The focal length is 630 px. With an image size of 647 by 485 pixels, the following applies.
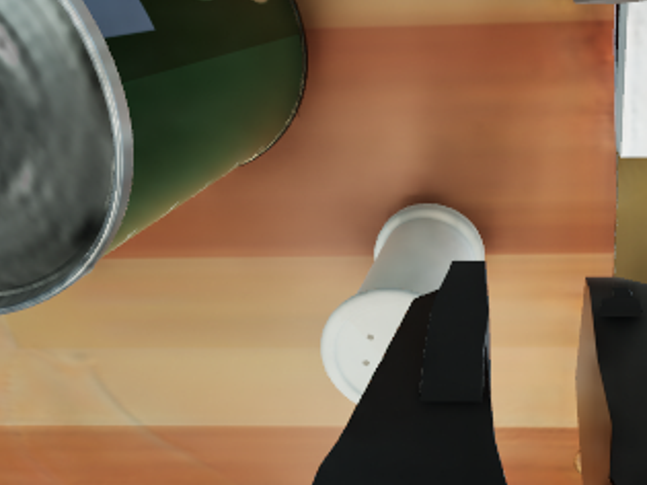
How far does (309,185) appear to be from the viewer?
0.577 ft

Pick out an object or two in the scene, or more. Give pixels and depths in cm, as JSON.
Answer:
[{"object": "green can", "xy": [142, 11], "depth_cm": 10.4}]

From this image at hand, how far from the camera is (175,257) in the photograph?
19.7 cm

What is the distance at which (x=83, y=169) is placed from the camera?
4.03 inches

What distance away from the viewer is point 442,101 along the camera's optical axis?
15.6 cm

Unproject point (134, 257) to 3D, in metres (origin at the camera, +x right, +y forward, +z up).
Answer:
(-0.049, 0.201, -0.004)

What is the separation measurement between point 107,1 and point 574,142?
0.104 m

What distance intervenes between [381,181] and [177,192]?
0.203 ft

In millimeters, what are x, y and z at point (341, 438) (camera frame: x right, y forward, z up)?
(3, 64, -19)

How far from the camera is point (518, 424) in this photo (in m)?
0.187

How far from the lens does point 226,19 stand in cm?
12.6

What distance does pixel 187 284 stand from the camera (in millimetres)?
200

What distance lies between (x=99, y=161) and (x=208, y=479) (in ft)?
0.517

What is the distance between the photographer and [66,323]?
0.715 ft

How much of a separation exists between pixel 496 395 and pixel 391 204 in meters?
0.067
